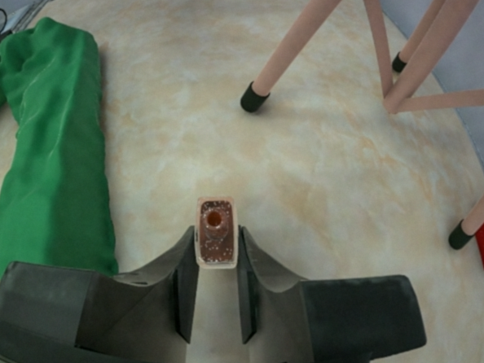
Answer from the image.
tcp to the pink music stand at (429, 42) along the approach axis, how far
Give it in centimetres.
I'd say 7.7 cm.
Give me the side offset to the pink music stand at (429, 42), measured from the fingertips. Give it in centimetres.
For the pink music stand at (429, 42): 14.5 cm to the right.
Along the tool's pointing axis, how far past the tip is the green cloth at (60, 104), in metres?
Looks like 0.103 m.
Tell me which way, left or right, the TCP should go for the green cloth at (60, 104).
It's left for the green cloth at (60, 104).
